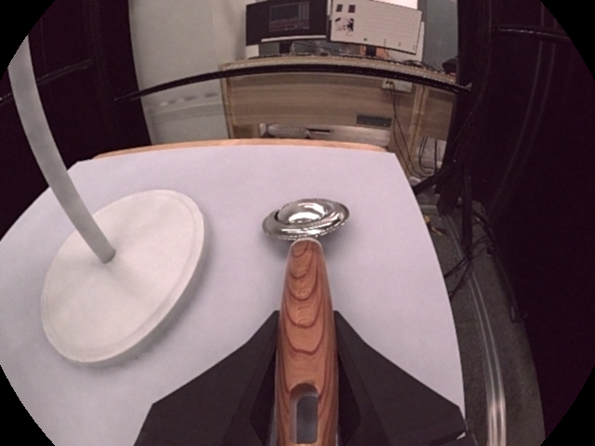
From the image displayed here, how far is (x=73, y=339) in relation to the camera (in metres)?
0.096

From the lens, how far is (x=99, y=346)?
98mm

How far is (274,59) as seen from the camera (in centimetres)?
101.5

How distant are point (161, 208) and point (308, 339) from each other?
208 millimetres

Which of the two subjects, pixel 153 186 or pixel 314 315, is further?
pixel 153 186

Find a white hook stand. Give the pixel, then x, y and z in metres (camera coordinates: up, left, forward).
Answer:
[133, 302], at (-0.058, 0.119, 0.128)

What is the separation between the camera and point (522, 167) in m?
0.674

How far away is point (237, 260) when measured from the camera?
172 mm

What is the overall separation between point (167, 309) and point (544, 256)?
3.606ft

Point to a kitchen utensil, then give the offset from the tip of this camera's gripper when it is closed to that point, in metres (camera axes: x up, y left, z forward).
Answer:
(301, 362), offset (0.001, 0.003, -0.038)

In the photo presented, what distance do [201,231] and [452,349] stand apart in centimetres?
21.0

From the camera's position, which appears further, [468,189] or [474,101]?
[468,189]

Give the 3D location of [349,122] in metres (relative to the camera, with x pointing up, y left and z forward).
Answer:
(0.608, -0.311, 1.252)

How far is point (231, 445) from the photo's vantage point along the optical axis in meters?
0.029

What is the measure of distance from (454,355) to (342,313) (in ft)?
0.274

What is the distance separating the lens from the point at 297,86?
115.4 cm

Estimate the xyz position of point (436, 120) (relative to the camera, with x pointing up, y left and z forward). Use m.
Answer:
(0.629, -0.851, 1.111)

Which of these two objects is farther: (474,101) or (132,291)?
(474,101)

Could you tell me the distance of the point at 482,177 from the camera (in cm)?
108.9
